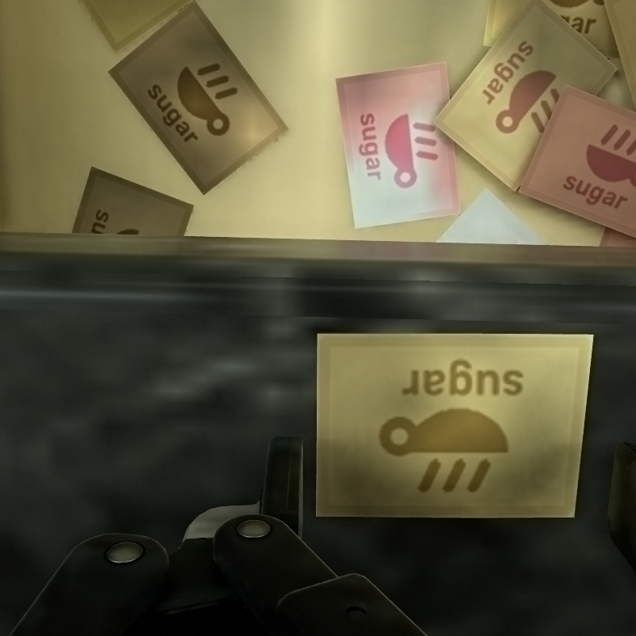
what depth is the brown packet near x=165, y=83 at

0.30 meters

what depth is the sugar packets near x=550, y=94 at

0.30 meters

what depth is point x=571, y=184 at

0.30 meters

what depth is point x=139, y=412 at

0.17 meters

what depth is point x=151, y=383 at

0.17 meters

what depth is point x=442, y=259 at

0.17 meters

